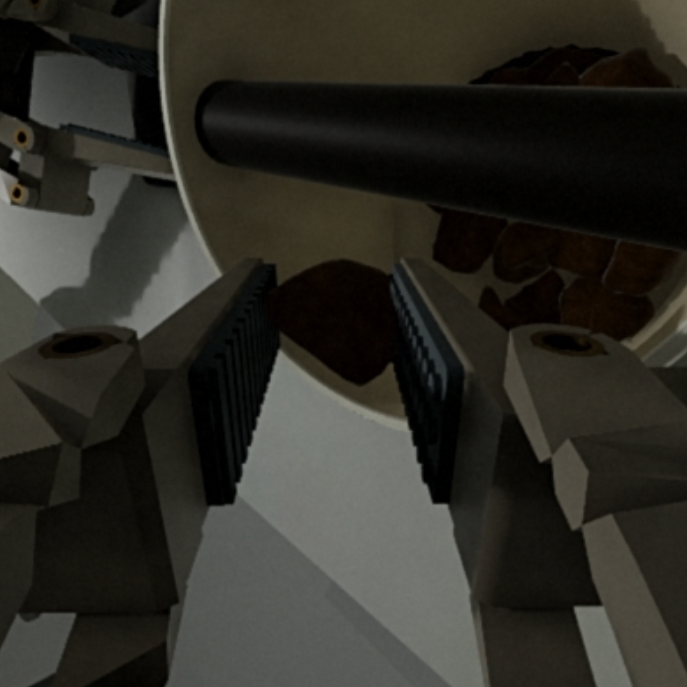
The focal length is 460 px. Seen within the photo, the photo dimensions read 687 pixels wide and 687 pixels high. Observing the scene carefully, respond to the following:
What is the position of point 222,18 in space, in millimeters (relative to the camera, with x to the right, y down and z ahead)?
(-35, -94, 137)

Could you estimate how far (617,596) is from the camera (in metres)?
0.02

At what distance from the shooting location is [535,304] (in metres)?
0.18

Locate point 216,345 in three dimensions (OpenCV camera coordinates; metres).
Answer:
(-0.015, 0.000, 0.055)

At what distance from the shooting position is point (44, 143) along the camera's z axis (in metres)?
0.16

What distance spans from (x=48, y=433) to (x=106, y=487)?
0.01m

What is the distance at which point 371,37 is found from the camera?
0.540 feet

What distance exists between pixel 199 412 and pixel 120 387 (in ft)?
0.05

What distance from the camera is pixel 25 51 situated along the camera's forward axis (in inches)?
7.04

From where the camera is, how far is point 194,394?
0.05 meters

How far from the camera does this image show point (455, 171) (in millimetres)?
96

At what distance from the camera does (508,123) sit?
0.286 ft

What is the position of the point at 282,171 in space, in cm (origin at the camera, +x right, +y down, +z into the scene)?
(-1.8, -4.9, 13.4)

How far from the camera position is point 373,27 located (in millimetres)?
161
